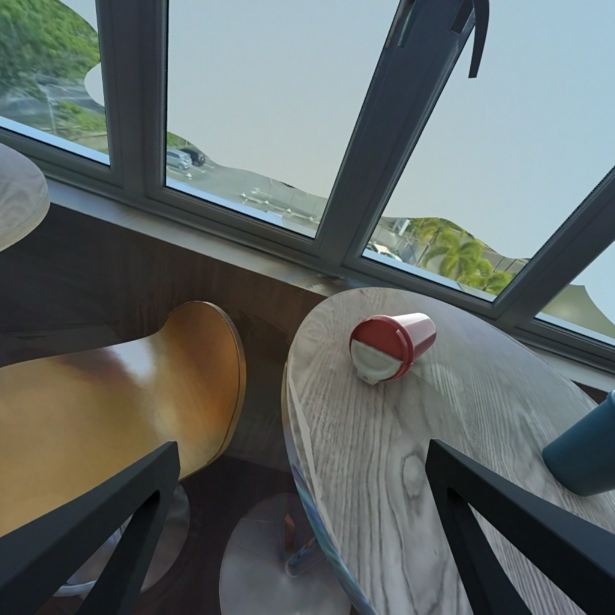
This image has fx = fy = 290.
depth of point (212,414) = 0.57 metres
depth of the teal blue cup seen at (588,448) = 0.33 metres
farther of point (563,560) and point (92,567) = point (92,567)
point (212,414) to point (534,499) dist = 0.59 metres
